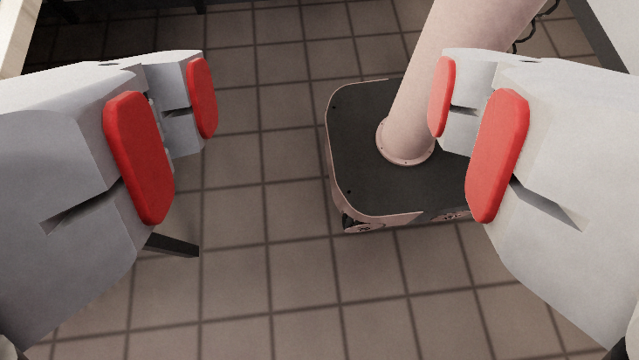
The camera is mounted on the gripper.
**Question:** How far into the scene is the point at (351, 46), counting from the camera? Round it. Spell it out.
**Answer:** one hundred thirty-nine centimetres

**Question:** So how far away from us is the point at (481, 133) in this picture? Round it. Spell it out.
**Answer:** seven centimetres

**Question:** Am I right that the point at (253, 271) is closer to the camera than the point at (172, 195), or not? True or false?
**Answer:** false

